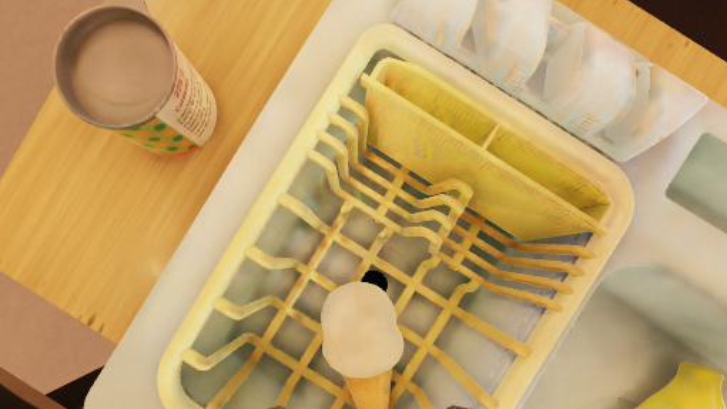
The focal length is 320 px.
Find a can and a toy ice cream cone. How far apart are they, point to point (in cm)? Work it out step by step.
Can: at (137, 54), depth ≈ 16.9 cm
Toy ice cream cone: at (349, 318), depth ≈ 14.2 cm
Gap in the image plane ≈ 17.6 cm
Depth gap = 16.9 - 14.2 = 2.7 cm
Total distance = √(gap in the image plane² + depth gap²) = √(17.6² + 2.7²) = 17.8 cm
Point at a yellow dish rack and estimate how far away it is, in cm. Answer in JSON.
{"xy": [559, 170], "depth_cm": 13.1}
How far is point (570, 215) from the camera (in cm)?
12.9
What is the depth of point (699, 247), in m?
0.134
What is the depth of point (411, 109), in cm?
12.8
